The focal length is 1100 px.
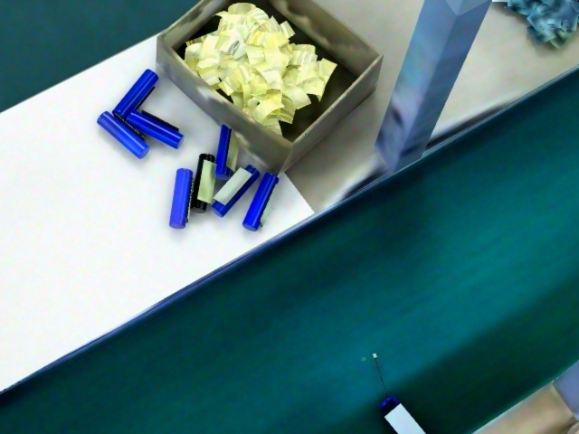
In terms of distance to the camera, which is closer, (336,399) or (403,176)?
(336,399)

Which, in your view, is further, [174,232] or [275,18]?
[275,18]

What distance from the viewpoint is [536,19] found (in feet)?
4.398

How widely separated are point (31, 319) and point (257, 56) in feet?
1.268

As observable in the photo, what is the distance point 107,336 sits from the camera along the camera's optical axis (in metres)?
1.193

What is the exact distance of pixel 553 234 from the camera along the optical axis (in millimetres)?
1269

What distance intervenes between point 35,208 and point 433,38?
499mm

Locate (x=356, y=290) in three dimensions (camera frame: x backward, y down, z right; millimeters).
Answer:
(-1233, 82, 75)

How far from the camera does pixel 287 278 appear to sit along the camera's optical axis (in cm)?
123.4

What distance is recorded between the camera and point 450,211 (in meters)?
1.272

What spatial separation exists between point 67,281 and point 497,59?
574mm

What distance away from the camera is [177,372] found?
119.0 cm

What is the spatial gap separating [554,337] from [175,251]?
1.419 feet

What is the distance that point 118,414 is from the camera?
1.171m

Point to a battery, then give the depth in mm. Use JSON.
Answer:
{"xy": [205, 182], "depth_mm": 1236}

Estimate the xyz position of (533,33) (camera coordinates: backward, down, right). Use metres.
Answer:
(-1.342, -0.224, 0.297)

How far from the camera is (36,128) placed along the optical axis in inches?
49.95
